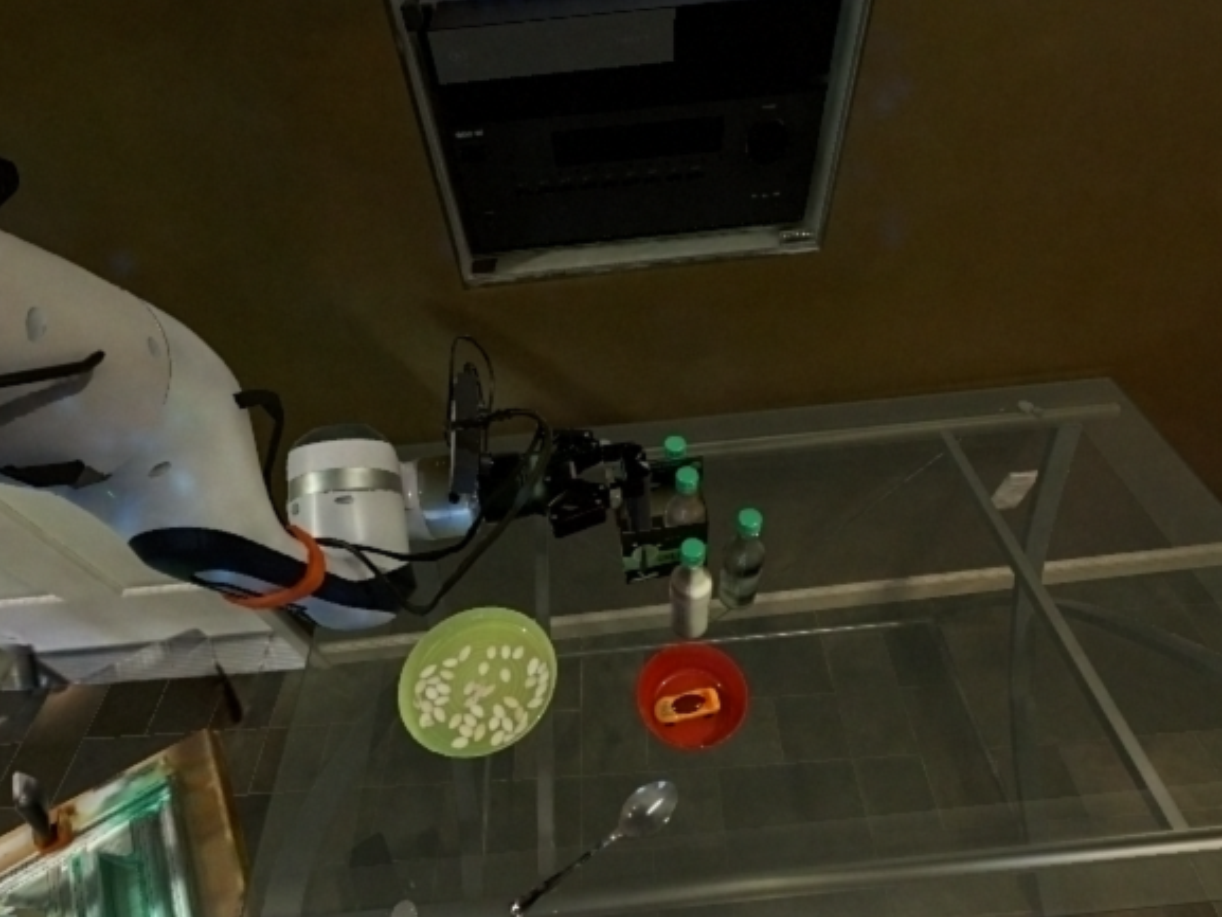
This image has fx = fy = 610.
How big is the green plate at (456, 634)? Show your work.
True size ≈ 18.5 cm
Opposite edges: (418, 741), (535, 623)
Size in the image = √((535 - 418)² + (741 - 623)²) = 166 px
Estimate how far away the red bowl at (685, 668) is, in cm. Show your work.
True size ≈ 12.0 cm
Opposite edges: (638, 696), (747, 696)
Size in the image = 747 - 638 = 109 px
Distance = focal length · true size / size in the image = 610 · 12.0 / 109 = 67.2 cm
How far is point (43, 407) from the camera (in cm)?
25.2
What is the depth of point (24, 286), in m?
0.241
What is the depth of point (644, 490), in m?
0.661
